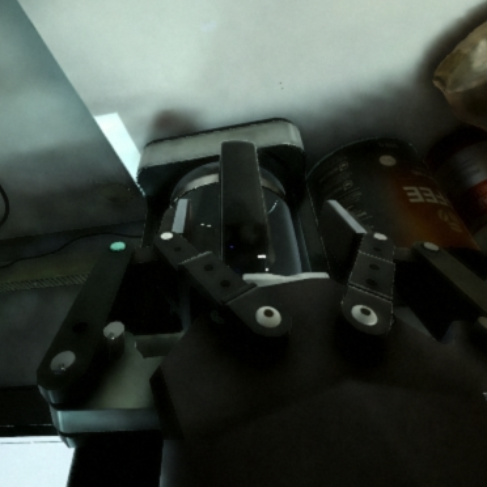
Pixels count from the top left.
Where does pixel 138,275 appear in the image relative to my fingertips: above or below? Below.
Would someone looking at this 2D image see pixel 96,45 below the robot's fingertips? No.
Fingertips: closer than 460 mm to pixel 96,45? Yes.
